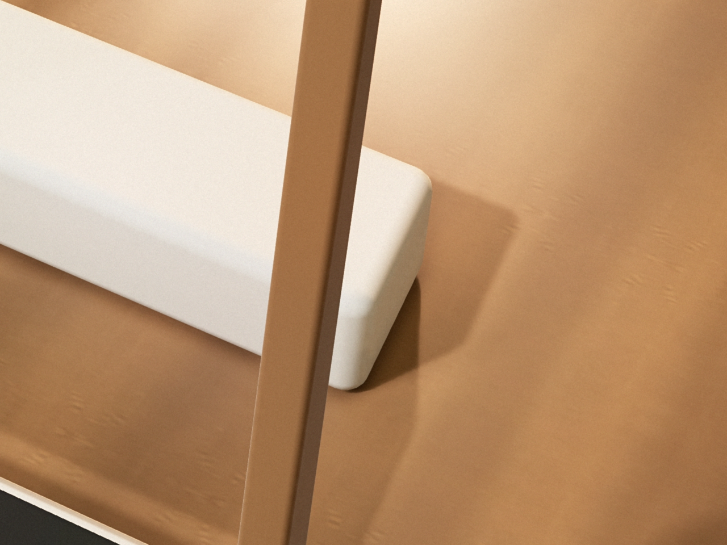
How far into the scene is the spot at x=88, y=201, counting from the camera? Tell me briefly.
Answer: Looking through the camera, the spot at x=88, y=201 is about 43.2 inches away.
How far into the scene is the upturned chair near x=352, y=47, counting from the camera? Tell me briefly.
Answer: Looking through the camera, the upturned chair near x=352, y=47 is about 27.0 inches away.
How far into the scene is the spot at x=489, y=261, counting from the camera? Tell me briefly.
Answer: Looking through the camera, the spot at x=489, y=261 is about 46.3 inches away.
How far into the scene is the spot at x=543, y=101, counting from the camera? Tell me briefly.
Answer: Looking through the camera, the spot at x=543, y=101 is about 49.3 inches away.
